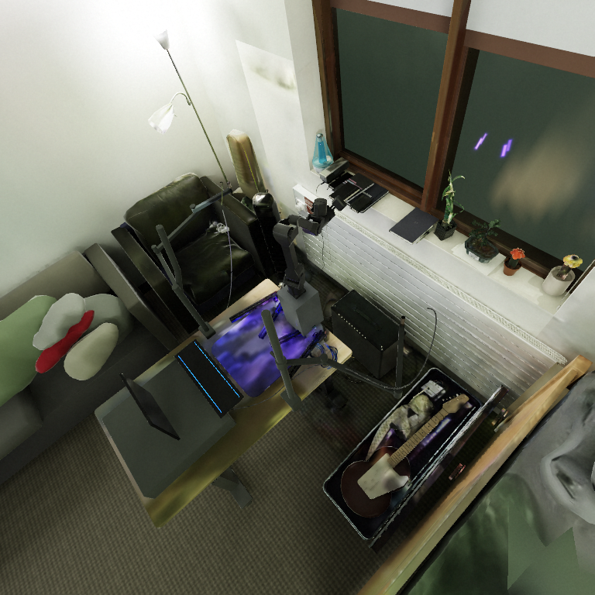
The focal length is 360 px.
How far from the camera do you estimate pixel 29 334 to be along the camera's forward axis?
217.9cm

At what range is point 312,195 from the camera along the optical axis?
7.481ft

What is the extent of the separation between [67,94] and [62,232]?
88.0 cm

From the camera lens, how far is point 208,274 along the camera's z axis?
2682 mm

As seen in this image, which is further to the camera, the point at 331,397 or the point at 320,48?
the point at 331,397

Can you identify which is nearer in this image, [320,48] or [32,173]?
[320,48]

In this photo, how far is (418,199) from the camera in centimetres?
186.6

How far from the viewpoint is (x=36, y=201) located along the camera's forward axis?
2275mm

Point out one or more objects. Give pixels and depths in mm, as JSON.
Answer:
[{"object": "bamboo plant", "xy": [442, 234], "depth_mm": 1672}, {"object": "dark grey book", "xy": [421, 222], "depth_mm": 1762}, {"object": "guitar", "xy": [365, 483], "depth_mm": 2045}, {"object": "large black notebook", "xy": [369, 193], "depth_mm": 1929}]

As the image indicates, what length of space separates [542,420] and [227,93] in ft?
8.166

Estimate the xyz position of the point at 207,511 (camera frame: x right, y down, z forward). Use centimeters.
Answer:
(-55.3, 131.3, 219.8)

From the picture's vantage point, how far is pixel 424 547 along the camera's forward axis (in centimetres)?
113.9

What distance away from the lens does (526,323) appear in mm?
1548

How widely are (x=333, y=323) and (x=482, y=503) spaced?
1.456m

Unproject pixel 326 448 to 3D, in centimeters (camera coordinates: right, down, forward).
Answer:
(18.5, 96.2, 228.9)

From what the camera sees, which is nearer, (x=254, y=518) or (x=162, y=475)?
(x=162, y=475)

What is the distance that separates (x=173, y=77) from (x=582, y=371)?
2.776 meters

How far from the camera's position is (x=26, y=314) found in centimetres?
213.8
